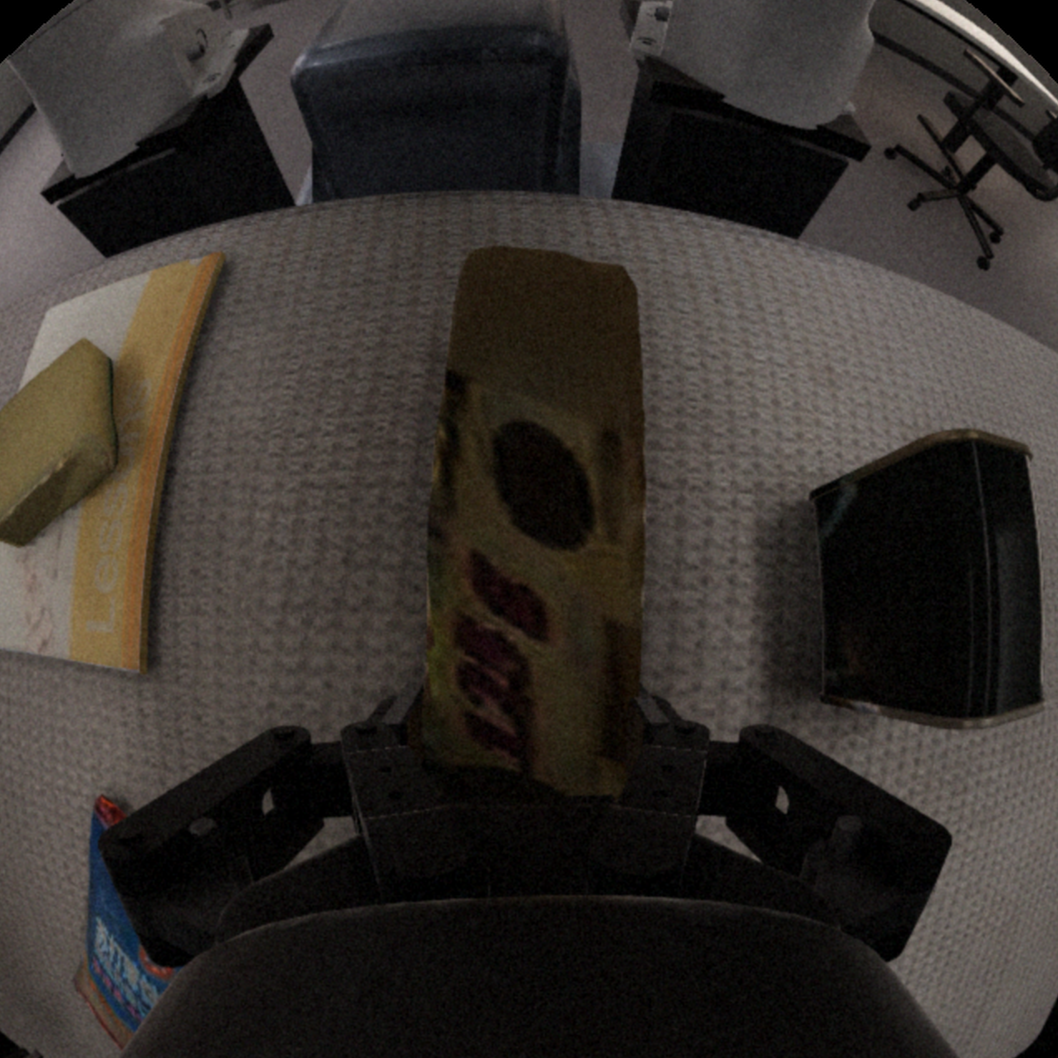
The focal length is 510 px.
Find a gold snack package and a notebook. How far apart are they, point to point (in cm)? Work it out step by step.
Gold snack package: pixel (567, 495), depth ≈ 13.4 cm
Notebook: pixel (102, 603), depth ≈ 17.1 cm
Gap across the image ≈ 20.0 cm
Depth gap = 17.1 - 13.4 = 3.7 cm
Total distance = √(gap across the image² + depth gap²) = √(20.0² + 3.7²) = 20.3 cm
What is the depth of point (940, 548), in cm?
10.7
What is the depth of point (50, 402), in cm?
15.1
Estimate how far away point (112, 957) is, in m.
0.14
